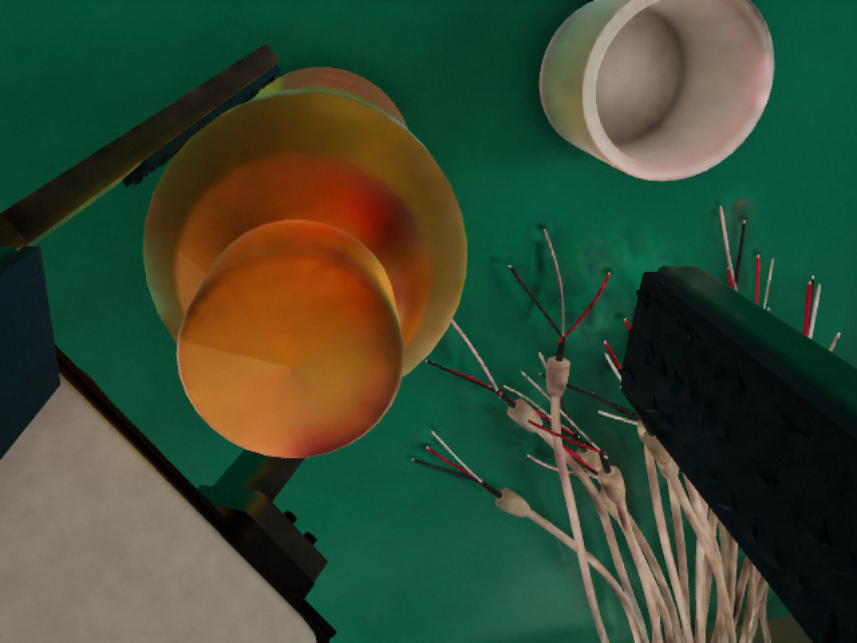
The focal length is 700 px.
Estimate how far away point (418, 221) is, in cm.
13.5
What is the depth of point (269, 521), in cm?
16.5
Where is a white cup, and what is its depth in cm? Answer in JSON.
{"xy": [613, 81], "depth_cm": 28.4}
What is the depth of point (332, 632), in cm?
17.6
